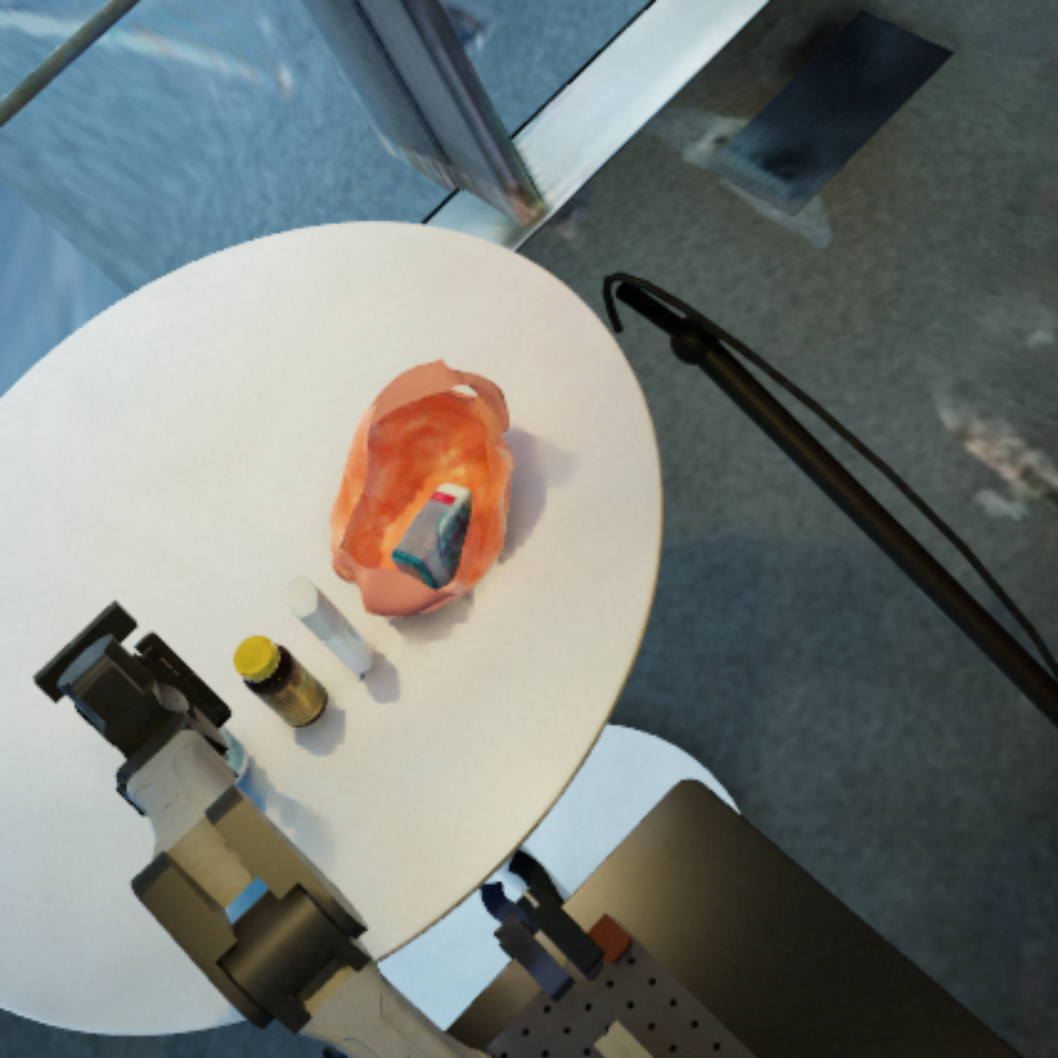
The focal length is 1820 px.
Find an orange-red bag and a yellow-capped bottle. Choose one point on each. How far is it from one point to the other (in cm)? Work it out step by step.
Orange-red bag: pixel (371, 507), depth ≈ 181.8 cm
Yellow-capped bottle: pixel (301, 704), depth ≈ 167.3 cm
Offset in the image plane ≈ 18.1 cm
Depth offset = 181.8 - 167.3 = 14.5 cm
Distance = √(offset in the image plane² + depth offset²) = √(18.1² + 14.5²) = 23.2 cm
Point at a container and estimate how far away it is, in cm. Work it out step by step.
Location: (445, 512)
Edge pixels: (415, 517), (461, 548)
Size in the image = √((461 - 415)² + (548 - 517)²) = 55 px
Actual size ≈ 5.3 cm
Distance = focal length · actual size / size in the image = 1820 · 5.3 / 55 = 175.4 cm
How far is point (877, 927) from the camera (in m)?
2.500
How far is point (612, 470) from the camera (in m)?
1.739
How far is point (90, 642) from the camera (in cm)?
147.6
